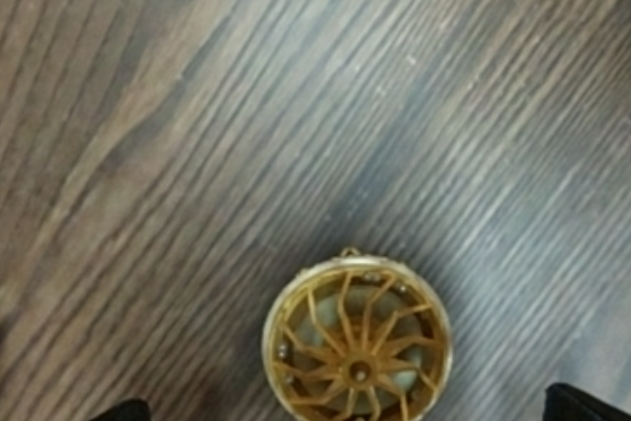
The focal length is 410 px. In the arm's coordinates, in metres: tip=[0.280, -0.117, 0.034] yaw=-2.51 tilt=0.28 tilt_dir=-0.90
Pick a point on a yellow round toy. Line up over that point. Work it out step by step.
Yellow round toy: pixel (366, 331)
Going straight down, the gripper lands at: (350, 399)
Offset right in the picture ≈ 0.004 m
Offset up in the picture ≈ 0.017 m
Picture right, in the arm's axes = (cos(yaw), sin(yaw)) = (cos(-2.51), sin(-2.51)) = (-0.807, -0.590)
Picture up, in the arm's axes = (-sin(yaw), cos(yaw)) = (0.590, -0.807)
Move = offset right · picture right + offset up · picture up = 0.004 · (-0.807, -0.590) + 0.017 · (0.590, -0.807) = (0.007, -0.016) m
New position = tip + move = (0.280, -0.117) + (0.007, -0.016) = (0.287, -0.133) m
Distance to move = √(0.007² + (-0.016)²) = 0.017 m
Lined up before moving (within 0.02 m)? 0.017 < 0.02, so yes
